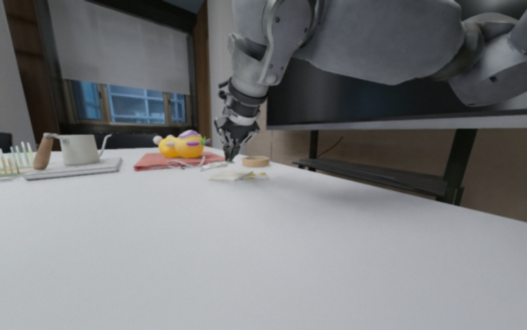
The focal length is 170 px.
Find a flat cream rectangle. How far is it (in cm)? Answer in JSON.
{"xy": [226, 176], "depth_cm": 41.5}
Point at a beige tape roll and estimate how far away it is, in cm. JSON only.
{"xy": [246, 160], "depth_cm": 58.4}
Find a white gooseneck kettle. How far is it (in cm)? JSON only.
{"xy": [73, 155], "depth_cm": 49.1}
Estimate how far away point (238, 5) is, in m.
0.191
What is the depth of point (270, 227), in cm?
22.2
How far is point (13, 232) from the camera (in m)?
0.206
